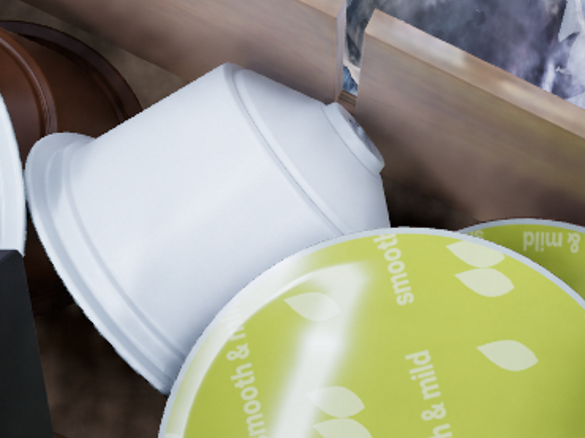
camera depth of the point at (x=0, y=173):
10.2 centimeters
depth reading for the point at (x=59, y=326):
15.0 centimeters
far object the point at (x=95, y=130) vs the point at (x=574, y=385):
the point at (x=95, y=130)
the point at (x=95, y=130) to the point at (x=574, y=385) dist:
8.8 centimeters
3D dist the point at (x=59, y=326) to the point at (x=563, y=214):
8.9 centimeters
